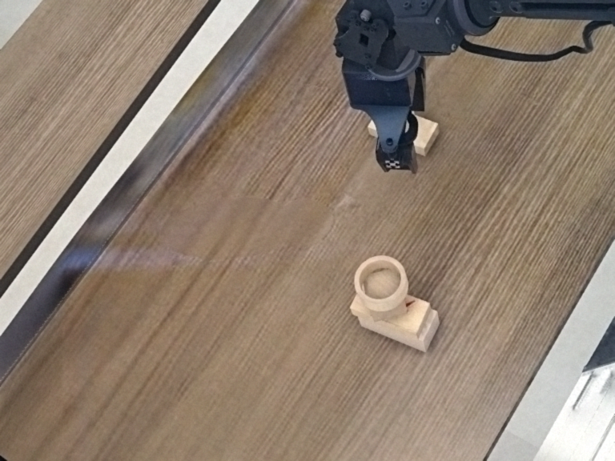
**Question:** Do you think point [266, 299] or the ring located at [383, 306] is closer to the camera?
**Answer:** ring located at [383, 306]

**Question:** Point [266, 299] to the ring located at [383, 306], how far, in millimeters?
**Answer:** 154

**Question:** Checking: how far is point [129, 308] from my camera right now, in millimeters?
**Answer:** 888

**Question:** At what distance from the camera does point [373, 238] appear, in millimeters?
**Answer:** 868

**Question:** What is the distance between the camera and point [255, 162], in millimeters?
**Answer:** 930

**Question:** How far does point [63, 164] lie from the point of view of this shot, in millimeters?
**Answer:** 808

